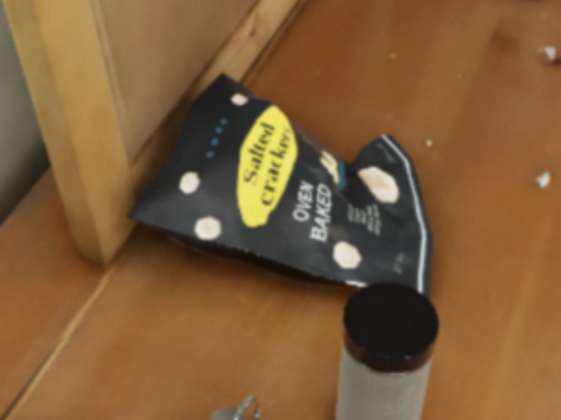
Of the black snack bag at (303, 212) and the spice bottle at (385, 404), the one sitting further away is the black snack bag.
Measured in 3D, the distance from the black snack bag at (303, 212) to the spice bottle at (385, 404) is 13.9cm.
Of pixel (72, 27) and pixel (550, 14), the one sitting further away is pixel (550, 14).
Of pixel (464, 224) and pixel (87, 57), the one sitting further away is pixel (464, 224).
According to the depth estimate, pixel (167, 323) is 58.2cm from the camera.
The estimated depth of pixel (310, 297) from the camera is 59.7cm.
